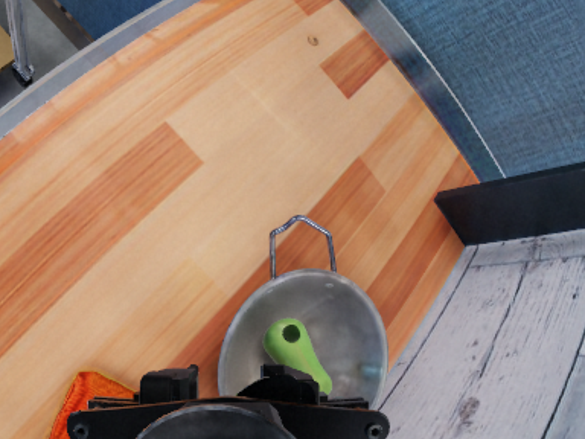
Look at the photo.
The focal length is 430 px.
**Work out how much farther the surface at (x=518, y=131) lies from the camera than the surface at (x=116, y=410) does. Say it as you would aloud.**
Twenty-two centimetres

**Please estimate how far the surface at (x=547, y=241) lies from the surface at (x=393, y=342). Say it as you would aloud.**
Twelve centimetres

**Depth estimate for the surface at (x=547, y=241), please. Say it as you would aloud.**
Twenty-four centimetres

**What depth does the camera see the surface at (x=51, y=52) at? Say it as you would aloud.**
Sixty-four centimetres

**What is the depth separation between the surface at (x=143, y=76) and the surface at (x=393, y=342), the farther of the two? Say it as you would aloud.**
Five centimetres

**Length of the straight line joining the surface at (x=518, y=131) and the surface at (x=51, y=52)? Say it as you would aloud.**
Seventy-three centimetres

**How much distance separates the camera from the surface at (x=166, y=23)? Say it as you would aloud.**
Twenty-two centimetres

